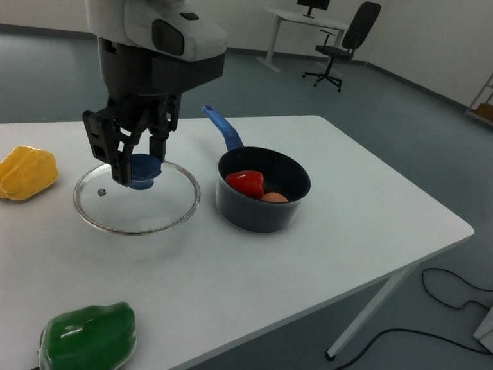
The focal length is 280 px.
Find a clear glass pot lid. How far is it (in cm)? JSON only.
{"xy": [164, 197], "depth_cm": 38.9}
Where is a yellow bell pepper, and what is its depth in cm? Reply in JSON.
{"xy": [40, 169], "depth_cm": 45.5}
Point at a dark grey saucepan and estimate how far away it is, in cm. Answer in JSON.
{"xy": [289, 184], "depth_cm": 59.2}
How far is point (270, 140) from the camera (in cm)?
80.6
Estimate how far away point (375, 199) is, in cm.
67.4
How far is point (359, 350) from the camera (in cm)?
115.0
